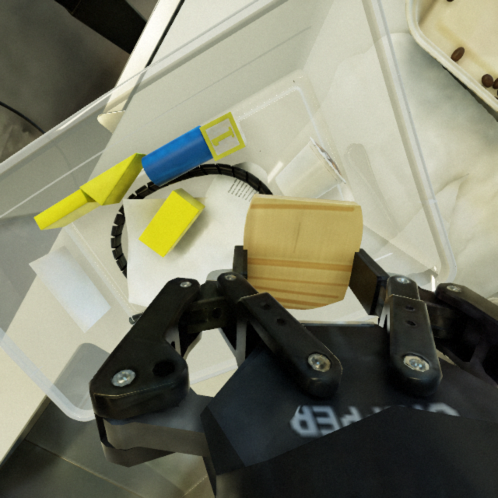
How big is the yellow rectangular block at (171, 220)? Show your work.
Physical size ≈ 6.4 cm
Edge pixels: (151, 248), (191, 195)
Apparent size = √((191 − 151)² + (248 − 195)²) = 66 px
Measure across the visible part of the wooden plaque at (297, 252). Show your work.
Physical size ≈ 6.2 cm
Edge pixels: (243, 248), (353, 257)
Apparent size = √((353 − 243)² + (257 − 248)²) = 110 px
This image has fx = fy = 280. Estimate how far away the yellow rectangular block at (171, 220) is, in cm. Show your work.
Depth = focal length × physical size ÷ apparent size = 280 × 6.4 ÷ 66 = 27.2 cm
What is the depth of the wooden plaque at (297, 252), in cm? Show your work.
Depth = focal length × physical size ÷ apparent size = 280 × 6.2 ÷ 110 = 15.8 cm
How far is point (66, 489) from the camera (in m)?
0.66
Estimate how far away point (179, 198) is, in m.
0.26
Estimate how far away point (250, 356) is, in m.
0.09
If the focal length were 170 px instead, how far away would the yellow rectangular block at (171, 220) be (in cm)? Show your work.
Depth = focal length × physical size ÷ apparent size = 170 × 6.4 ÷ 66 = 16.5 cm
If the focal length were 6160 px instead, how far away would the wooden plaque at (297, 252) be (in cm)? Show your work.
Depth = focal length × physical size ÷ apparent size = 6160 × 6.2 ÷ 110 = 347.2 cm
